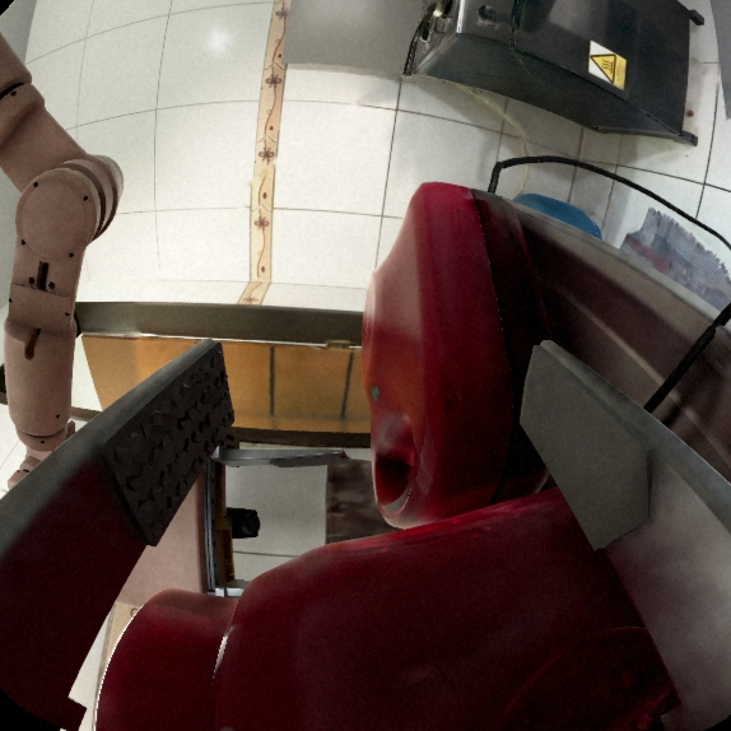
> Which is the more faraway one, the surface at <462, 206> or the surface at <103, 386>?
A: the surface at <462, 206> B: the surface at <103, 386>
B: the surface at <103, 386>
> Which is the more faraway one, the surface at <350, 355> or the surface at <52, 362>?
A: the surface at <52, 362> B: the surface at <350, 355>
B: the surface at <350, 355>
> Which is the more faraway one, the surface at <91, 362> or the surface at <369, 395>?
A: the surface at <91, 362> B: the surface at <369, 395>
A: the surface at <91, 362>
> What's the z-distance of the surface at <275, 410> from the camera?
A: 2.9 ft B: 4.6 ft
B: 4.6 ft
> Measure how far the surface at <52, 362> and the surface at <91, 362> are from each other.
A: 8.0 ft B: 13.4 ft C: 4.7 ft
C: 4.7 ft
> Estimate, in the real 3D scene, the distance from the surface at <369, 395> to the surface at <462, 206>.
A: 0.6 ft B: 0.3 ft C: 0.4 ft D: 0.9 ft
C: 0.4 ft
